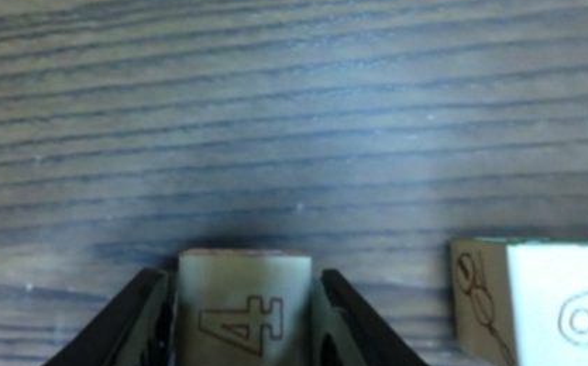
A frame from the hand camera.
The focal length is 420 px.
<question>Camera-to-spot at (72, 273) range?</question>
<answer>11.9 centimetres</answer>
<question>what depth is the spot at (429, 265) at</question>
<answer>13.4 centimetres</answer>
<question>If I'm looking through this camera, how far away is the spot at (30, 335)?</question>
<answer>11.7 centimetres</answer>
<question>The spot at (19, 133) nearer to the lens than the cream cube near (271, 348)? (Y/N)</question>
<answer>N</answer>
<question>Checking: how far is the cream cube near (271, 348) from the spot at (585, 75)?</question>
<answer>13.1 centimetres</answer>
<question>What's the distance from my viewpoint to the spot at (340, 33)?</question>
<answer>13.7 centimetres</answer>
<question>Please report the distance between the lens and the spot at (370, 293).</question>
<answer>13.1 centimetres</answer>
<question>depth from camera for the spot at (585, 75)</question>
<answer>14.6 centimetres</answer>
